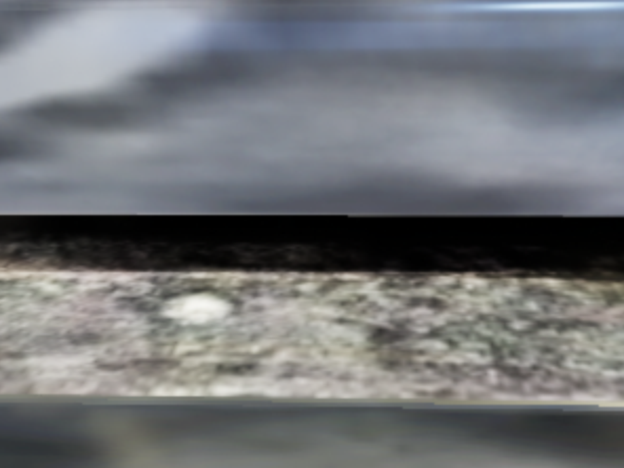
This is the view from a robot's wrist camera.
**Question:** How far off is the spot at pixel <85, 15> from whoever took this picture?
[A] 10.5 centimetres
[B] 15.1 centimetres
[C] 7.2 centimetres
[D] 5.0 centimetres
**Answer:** [B] 15.1 centimetres

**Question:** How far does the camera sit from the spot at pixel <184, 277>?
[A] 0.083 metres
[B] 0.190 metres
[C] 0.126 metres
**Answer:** [B] 0.190 metres

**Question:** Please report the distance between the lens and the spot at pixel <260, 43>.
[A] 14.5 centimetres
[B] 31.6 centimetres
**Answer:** [A] 14.5 centimetres

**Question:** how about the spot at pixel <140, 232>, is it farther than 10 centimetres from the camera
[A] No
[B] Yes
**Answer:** [B] Yes

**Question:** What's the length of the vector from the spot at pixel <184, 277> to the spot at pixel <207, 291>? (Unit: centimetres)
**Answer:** 1.4 centimetres.

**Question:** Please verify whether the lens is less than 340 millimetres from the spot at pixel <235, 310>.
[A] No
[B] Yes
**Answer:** [B] Yes

